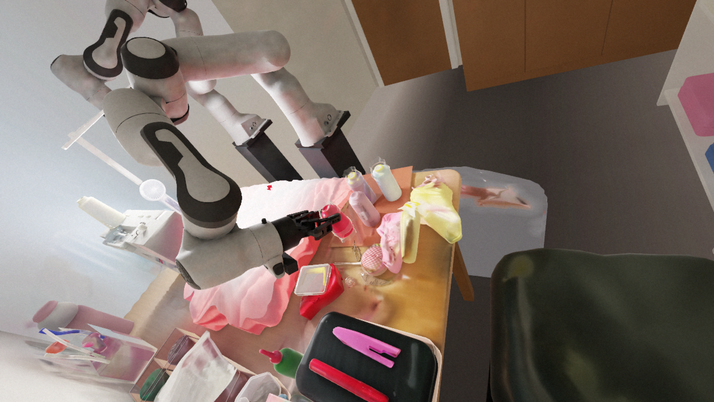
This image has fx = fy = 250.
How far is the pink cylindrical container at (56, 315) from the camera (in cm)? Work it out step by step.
True size: about 9.4 cm
Opposite edges: (44, 304), (66, 325)
Size in the image = sqrt((66 - 44)^2 + (325 - 304)^2) = 30 px
Depth = focal length * true size / size in the image = 250 * 9.4 / 30 = 78.3 cm
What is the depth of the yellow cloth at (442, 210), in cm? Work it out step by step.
True size: about 15.0 cm
Opposite edges: (412, 190), (461, 222)
Size in the image = sqrt((461 - 412)^2 + (222 - 190)^2) = 59 px
Depth = focal length * true size / size in the image = 250 * 15.0 / 59 = 63.6 cm
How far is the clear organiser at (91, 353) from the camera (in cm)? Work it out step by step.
True size: about 15.0 cm
Opposite edges: (92, 377), (100, 327)
Size in the image = sqrt((100 - 92)^2 + (377 - 327)^2) = 51 px
Depth = focal length * true size / size in the image = 250 * 15.0 / 51 = 73.5 cm
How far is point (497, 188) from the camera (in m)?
0.885
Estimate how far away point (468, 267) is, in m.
1.198
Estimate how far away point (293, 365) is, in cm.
50.9
